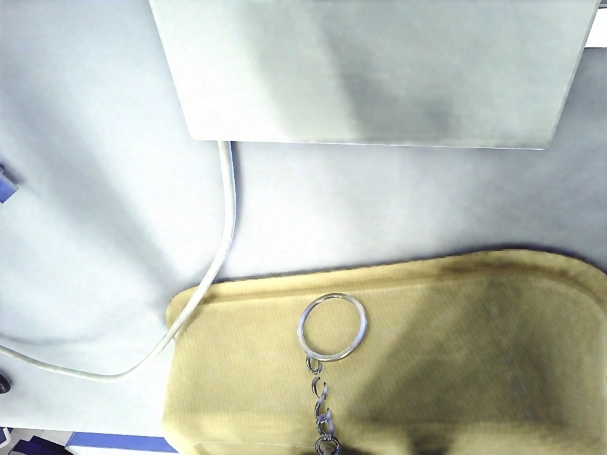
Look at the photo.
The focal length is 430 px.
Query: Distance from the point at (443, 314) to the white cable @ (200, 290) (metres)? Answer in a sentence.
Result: The actual distance between the white cable @ (200, 290) and the point at (443, 314) is close to 0.09 m.
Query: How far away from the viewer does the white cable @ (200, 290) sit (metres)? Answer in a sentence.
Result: Relative to the camera, the white cable @ (200, 290) sits at a depth of 0.17 m.
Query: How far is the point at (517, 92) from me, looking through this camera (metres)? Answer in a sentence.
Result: The point at (517, 92) has a depth from the camera of 0.07 m.
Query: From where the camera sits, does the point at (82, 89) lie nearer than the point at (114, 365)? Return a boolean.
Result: True
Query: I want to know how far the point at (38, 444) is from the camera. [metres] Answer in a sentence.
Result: From the lens, the point at (38, 444) is about 0.40 m away.
